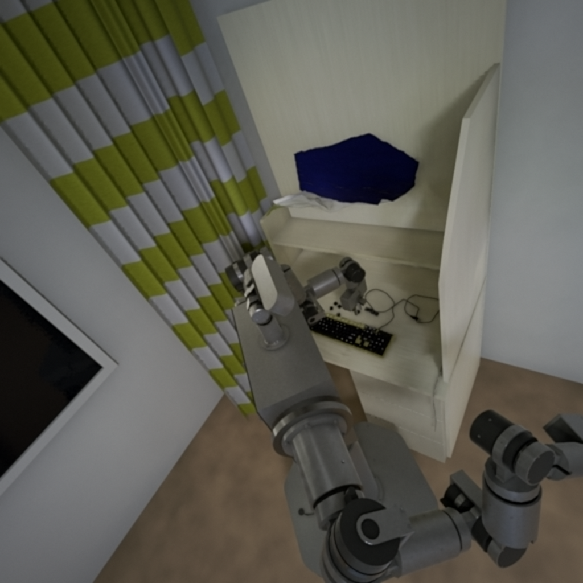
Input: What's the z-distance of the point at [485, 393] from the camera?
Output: 2.10 m
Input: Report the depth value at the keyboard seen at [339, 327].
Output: 1.74 m
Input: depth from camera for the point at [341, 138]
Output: 1.57 m
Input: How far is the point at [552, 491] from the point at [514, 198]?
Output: 1.34 m
